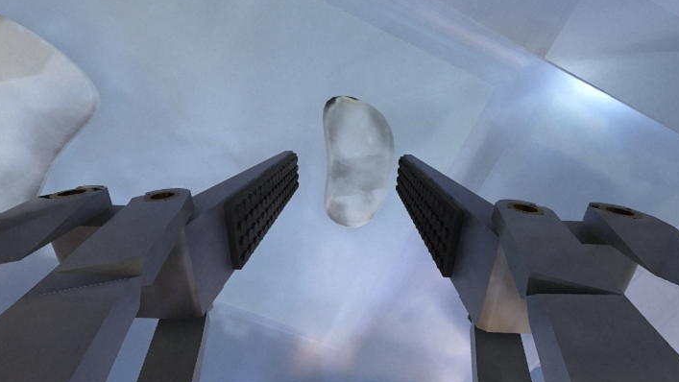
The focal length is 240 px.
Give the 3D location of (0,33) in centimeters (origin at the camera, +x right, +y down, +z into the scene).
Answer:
(-18.5, -8.7, 13.3)

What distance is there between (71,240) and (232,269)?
32mm

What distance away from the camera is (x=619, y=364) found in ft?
0.06

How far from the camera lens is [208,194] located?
0.06 metres

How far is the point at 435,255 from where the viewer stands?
0.07m

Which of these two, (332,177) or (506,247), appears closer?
(506,247)

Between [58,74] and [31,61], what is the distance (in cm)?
1.4

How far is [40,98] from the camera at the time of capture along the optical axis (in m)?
0.14

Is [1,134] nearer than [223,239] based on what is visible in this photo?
No

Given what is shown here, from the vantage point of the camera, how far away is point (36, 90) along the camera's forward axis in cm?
13.7

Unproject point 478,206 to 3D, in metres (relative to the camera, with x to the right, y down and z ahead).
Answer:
(0.035, 0.004, 0.058)

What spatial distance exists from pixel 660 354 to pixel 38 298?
0.05 m

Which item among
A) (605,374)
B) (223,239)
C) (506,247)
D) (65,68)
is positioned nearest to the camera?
(605,374)

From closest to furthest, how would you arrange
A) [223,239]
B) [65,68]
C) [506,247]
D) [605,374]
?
[605,374]
[506,247]
[223,239]
[65,68]

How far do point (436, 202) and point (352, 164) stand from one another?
0.247 feet

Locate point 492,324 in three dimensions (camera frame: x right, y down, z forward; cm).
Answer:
(3.2, 2.8, 4.9)

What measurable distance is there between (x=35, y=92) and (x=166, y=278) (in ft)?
0.58

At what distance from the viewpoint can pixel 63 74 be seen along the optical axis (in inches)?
5.42

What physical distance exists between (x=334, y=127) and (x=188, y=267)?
10.1 centimetres

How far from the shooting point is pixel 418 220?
89 mm

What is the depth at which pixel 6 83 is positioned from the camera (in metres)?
0.14

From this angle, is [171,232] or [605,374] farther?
[171,232]

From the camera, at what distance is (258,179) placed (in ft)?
0.26
